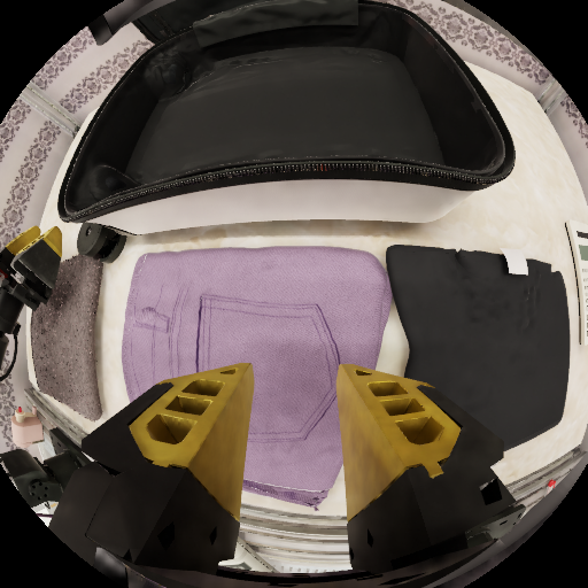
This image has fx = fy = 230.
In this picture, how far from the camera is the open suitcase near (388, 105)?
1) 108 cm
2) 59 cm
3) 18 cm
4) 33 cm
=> 3)
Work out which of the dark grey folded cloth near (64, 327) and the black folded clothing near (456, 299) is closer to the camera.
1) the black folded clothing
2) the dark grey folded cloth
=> 1)
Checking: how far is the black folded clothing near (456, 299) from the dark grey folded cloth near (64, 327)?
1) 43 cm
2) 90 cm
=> 1)
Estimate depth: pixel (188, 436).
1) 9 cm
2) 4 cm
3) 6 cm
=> 2)
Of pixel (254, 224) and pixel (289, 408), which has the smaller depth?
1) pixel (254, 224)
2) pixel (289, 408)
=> 2)
